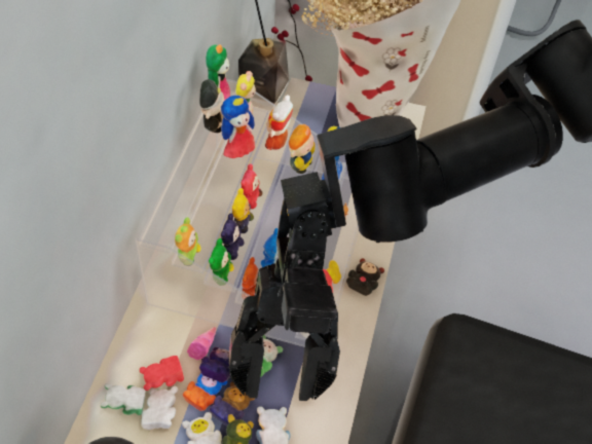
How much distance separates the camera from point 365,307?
1.064 metres

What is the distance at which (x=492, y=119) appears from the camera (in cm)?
84.4

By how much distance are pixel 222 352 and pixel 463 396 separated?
16.46 inches

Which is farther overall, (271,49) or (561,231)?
(561,231)

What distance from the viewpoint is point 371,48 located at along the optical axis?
1.031 metres

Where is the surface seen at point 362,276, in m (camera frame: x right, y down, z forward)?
(0.092, 0.077, 1.077)

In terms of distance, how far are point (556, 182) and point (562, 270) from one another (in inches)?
9.82

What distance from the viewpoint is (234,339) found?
2.878 feet

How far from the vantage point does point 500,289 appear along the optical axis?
1.613m

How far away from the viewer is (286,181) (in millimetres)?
851

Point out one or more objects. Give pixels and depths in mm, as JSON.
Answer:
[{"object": "decorative red berry sprig", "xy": [295, 6], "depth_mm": 1275}, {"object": "orange haired figurine", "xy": [304, 137], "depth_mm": 1078}, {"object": "bear figurine", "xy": [268, 418], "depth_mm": 937}]

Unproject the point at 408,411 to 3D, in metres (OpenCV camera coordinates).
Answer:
(0.173, 0.293, 1.192)

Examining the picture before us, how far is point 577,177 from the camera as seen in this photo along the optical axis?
181.6cm

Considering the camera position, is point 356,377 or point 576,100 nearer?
point 576,100

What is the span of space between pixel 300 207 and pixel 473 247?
973 millimetres

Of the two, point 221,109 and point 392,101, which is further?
point 392,101

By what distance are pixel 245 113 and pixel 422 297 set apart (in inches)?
28.61

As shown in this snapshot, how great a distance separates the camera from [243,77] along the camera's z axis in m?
1.049
